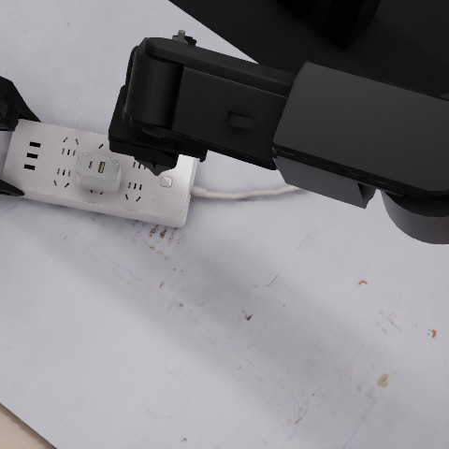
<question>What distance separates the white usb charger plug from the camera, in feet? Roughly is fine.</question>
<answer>4 feet</answer>
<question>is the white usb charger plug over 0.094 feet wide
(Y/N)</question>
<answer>Y</answer>
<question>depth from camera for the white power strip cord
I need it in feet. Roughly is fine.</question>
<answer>4 feet</answer>
